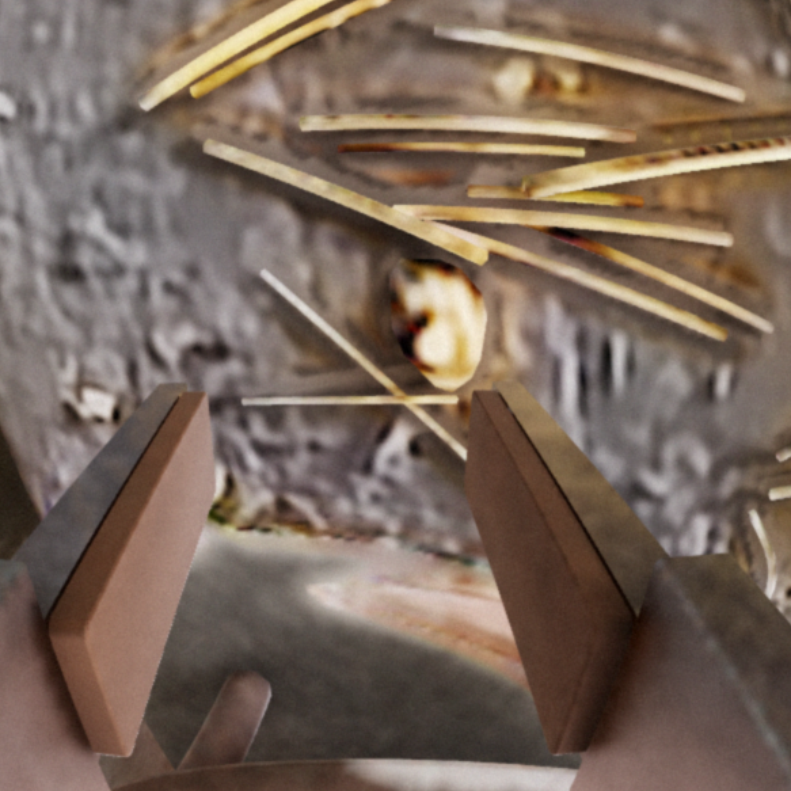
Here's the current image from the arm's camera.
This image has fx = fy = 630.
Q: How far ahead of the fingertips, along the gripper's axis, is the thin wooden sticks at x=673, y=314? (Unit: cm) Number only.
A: 6.8
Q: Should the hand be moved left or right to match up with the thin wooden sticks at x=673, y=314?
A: right
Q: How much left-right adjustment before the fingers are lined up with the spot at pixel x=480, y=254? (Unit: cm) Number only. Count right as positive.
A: 3.3
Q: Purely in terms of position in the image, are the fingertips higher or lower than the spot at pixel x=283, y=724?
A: higher
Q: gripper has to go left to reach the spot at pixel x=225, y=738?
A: yes
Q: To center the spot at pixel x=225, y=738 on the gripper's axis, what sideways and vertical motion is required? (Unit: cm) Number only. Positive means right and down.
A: -3.5, 13.1
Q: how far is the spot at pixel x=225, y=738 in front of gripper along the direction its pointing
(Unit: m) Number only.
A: 0.053
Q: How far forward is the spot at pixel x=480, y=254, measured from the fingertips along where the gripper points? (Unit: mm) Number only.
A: 70
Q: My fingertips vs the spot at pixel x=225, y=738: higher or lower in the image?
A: higher
